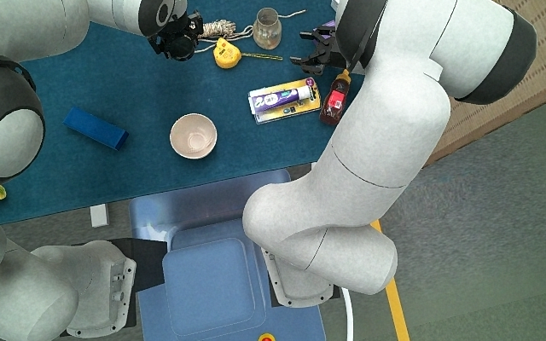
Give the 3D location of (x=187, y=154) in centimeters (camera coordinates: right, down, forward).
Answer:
(-22.6, -4.2, 91.8)

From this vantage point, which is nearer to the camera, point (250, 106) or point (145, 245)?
point (250, 106)

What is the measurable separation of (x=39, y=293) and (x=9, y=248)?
95 millimetres

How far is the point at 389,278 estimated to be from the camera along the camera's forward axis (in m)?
0.517

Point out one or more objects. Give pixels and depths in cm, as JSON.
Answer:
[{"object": "blue box", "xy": [111, 132], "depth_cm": 92.1}, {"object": "jar", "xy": [264, 26], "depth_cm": 93.9}, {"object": "coiled rope", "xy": [217, 26], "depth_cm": 99.6}, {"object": "purple toothpaste tube", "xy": [268, 103], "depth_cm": 94.6}, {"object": "brown sauce bottle", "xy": [338, 101], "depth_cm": 94.3}, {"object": "yellow tape measure", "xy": [224, 59], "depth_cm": 97.5}]

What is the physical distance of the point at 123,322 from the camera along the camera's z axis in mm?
824

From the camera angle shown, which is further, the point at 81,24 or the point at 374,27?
the point at 81,24

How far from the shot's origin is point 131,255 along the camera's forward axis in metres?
0.866

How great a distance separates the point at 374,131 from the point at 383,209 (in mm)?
118

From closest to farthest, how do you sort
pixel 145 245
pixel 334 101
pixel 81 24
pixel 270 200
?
pixel 81 24 < pixel 270 200 < pixel 334 101 < pixel 145 245

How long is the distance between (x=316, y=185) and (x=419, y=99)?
6.57 inches

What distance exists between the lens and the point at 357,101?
37.9 cm

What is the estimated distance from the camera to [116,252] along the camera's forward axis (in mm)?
841

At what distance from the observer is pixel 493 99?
38.4 centimetres

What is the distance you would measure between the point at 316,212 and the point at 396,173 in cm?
12.3

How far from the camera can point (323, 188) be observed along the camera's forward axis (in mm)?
436

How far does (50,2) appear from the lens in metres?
0.367

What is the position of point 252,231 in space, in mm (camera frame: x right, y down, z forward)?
(-32, 93, 534)
